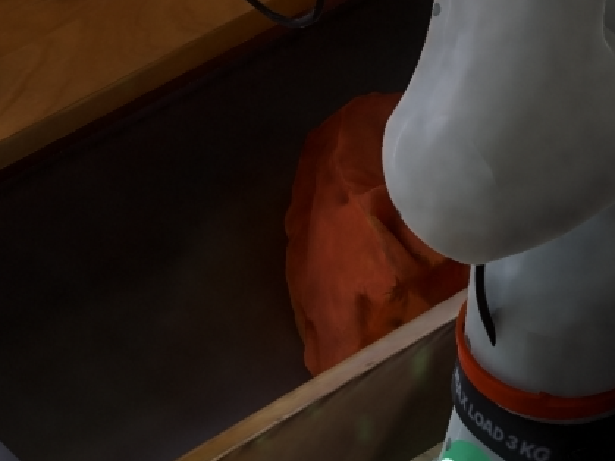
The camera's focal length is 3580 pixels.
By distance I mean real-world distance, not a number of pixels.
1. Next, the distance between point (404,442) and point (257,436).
0.16 m
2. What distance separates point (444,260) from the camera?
2.44 m
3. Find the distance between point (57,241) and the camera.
2.62 m
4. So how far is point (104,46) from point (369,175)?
0.21 m
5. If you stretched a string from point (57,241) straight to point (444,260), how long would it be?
0.33 m
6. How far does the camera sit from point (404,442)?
2.38 m
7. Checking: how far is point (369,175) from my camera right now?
2.50 m
